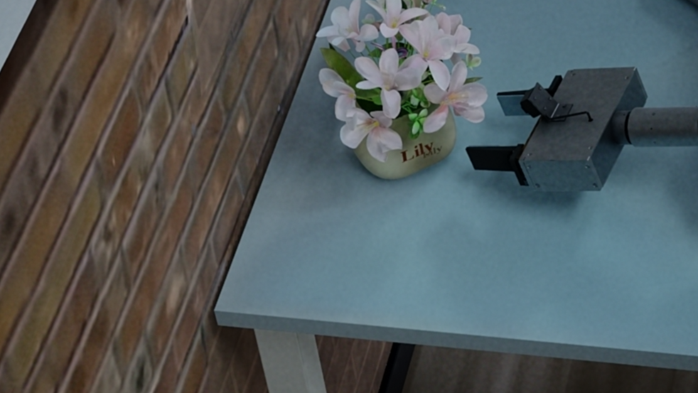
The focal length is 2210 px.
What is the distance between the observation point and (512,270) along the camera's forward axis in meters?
2.33

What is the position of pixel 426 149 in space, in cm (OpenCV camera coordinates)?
(8.5, -5.2, 243.3)

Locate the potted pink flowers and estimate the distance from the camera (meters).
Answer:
(405, 137), 2.413 meters

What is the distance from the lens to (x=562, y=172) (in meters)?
2.31

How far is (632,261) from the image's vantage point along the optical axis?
231.8cm

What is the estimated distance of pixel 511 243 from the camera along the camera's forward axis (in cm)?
236.0

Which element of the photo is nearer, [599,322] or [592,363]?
[599,322]

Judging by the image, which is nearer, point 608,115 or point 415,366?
point 608,115

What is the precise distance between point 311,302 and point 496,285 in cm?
19.6

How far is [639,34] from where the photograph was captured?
257.1 cm

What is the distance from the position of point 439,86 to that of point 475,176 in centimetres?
16.1

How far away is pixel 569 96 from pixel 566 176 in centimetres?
11.1

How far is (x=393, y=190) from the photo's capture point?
8.010 feet

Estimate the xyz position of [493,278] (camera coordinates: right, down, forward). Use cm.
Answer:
(15.2, 8.6, 232.7)

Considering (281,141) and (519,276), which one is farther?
(281,141)

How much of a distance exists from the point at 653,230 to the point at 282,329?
408 mm

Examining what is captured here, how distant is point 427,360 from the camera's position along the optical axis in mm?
3248

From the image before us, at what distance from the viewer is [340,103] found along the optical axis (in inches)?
92.27
